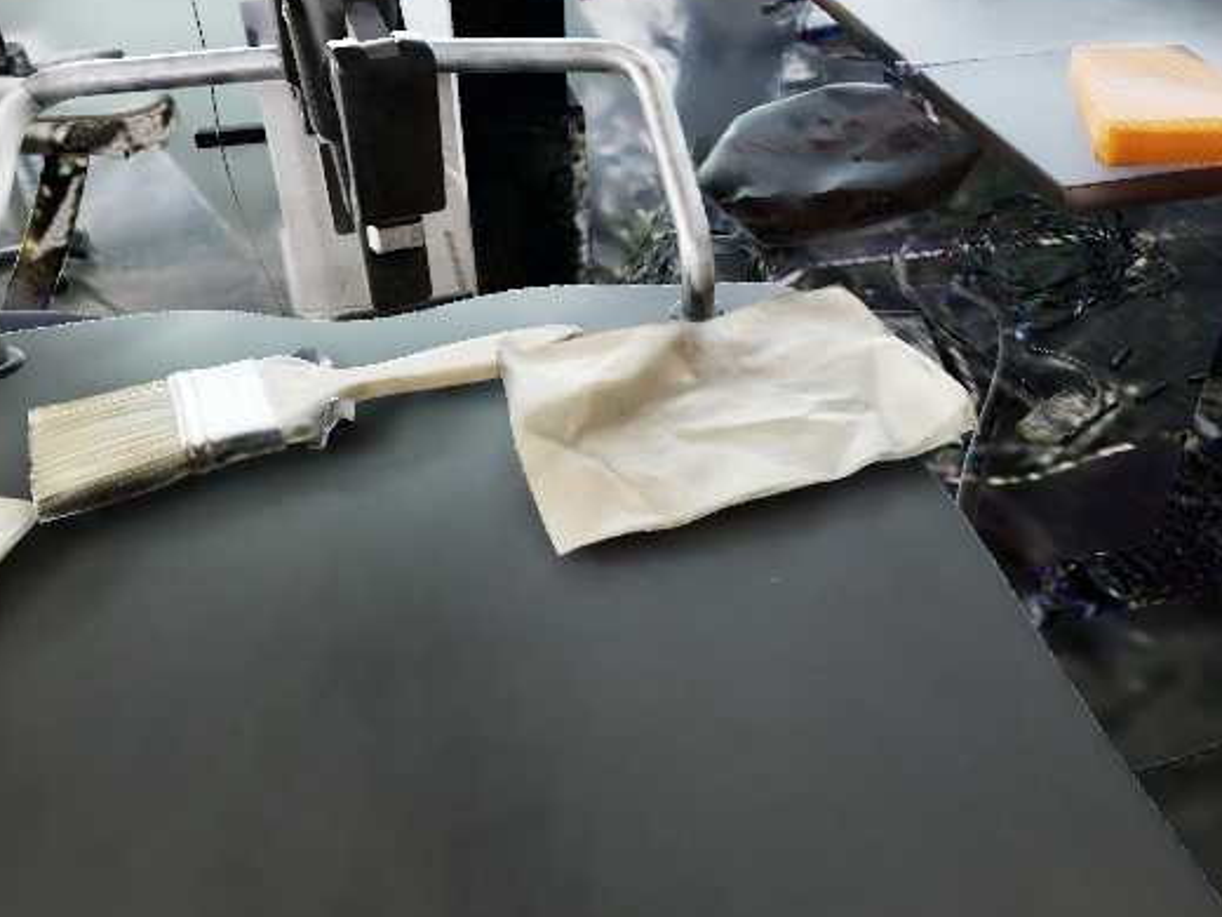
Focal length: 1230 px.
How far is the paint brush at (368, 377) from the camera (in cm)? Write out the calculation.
Actual size ~ 20.6 cm
Edge pixels: (33, 467), (571, 324)
Size in pixels = sqrt((571 - 33)**2 + (467 - 324)**2) = 557 px
Distance = focal length * actual size / size in pixels = 1230 * 20.6 / 557 = 45.5 cm
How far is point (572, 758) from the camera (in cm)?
35.1
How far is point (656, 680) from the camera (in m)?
0.37
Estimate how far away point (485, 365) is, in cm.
48.7
